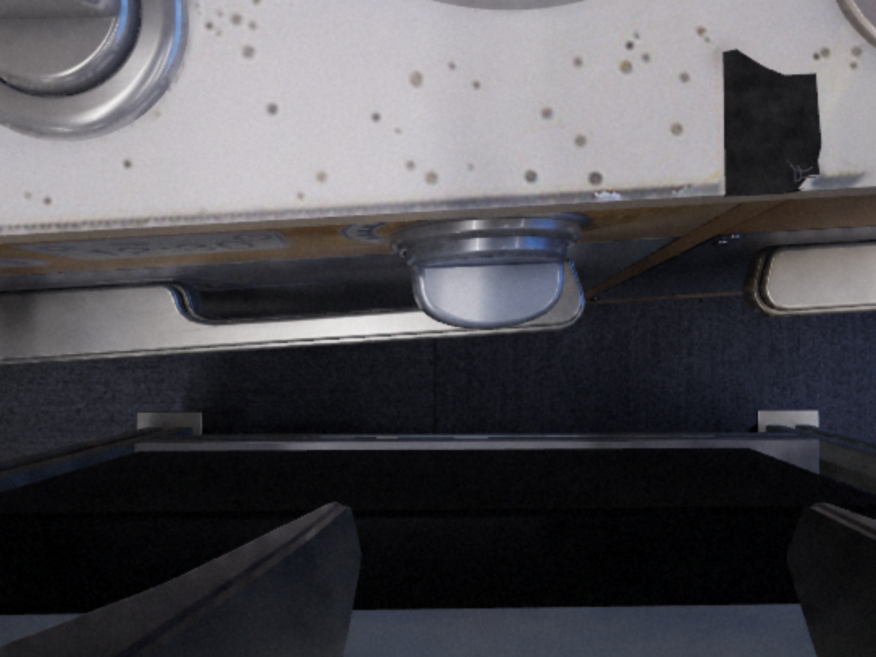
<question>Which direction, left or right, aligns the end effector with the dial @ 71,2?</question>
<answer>left</answer>
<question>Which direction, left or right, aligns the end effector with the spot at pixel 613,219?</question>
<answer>right</answer>
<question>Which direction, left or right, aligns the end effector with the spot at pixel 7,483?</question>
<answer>left</answer>
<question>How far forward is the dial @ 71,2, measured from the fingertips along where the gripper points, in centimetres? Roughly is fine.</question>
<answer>10 centimetres</answer>
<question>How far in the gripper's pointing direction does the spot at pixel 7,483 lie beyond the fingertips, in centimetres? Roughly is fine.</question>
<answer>19 centimetres</answer>
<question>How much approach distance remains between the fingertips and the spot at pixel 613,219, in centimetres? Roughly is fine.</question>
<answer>14 centimetres</answer>
